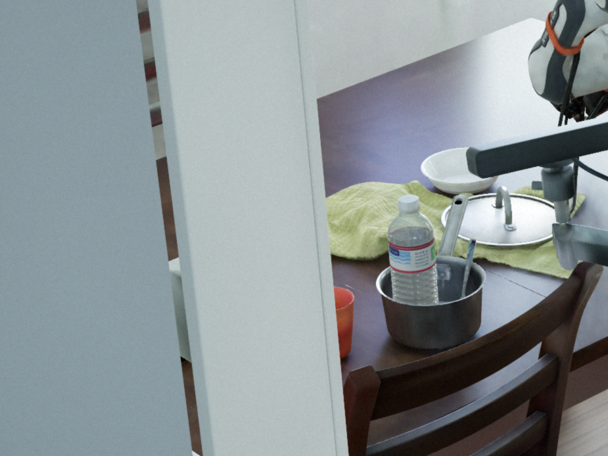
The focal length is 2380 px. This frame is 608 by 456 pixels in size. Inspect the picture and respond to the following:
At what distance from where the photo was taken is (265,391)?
2405mm

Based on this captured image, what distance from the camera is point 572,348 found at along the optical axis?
3175 mm

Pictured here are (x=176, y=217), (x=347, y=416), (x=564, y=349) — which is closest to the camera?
(x=176, y=217)

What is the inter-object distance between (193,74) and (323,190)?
217 millimetres

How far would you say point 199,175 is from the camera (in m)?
2.269

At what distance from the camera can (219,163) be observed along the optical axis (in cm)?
227.9

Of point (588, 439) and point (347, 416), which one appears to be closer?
point (347, 416)

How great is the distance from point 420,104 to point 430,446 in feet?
3.929

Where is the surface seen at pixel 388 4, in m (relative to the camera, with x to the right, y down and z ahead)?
(0.175, -0.464, 4.945)

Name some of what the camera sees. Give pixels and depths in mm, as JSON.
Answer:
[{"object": "grey saucepan", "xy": [421, 321], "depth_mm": 3274}, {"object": "clear water bottle", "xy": [406, 236], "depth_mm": 3275}]

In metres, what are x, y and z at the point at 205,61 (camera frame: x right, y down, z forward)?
(-0.092, -0.156, 2.232)

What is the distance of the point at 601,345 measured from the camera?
3.298 metres

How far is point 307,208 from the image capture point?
236.6cm

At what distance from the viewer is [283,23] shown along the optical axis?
2276 mm

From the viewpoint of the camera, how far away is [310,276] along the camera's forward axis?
2396 millimetres

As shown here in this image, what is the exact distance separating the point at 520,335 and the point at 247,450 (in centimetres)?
69.1

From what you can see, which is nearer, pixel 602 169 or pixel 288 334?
pixel 288 334

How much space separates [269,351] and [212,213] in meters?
0.178
